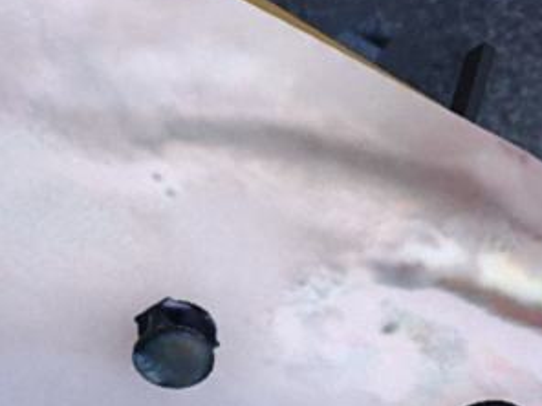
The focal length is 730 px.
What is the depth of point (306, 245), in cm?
11.3
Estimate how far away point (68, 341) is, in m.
0.124
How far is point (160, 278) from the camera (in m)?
0.117
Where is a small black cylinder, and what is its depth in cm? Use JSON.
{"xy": [180, 346], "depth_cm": 11.4}
